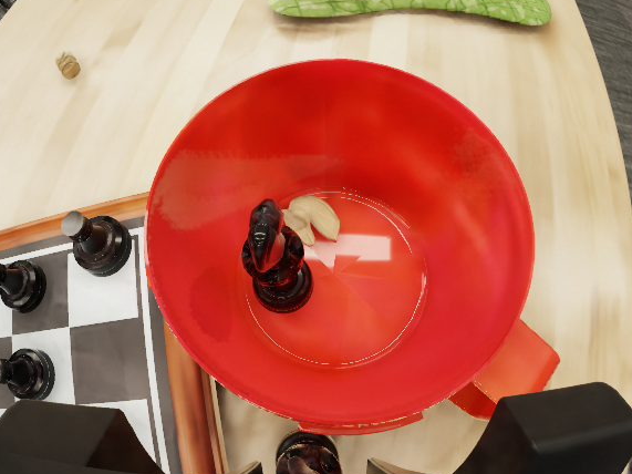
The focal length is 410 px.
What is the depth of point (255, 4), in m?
0.276
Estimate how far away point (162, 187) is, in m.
0.142
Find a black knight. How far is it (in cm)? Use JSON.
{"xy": [289, 278], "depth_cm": 16.2}
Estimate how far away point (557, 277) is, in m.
0.207
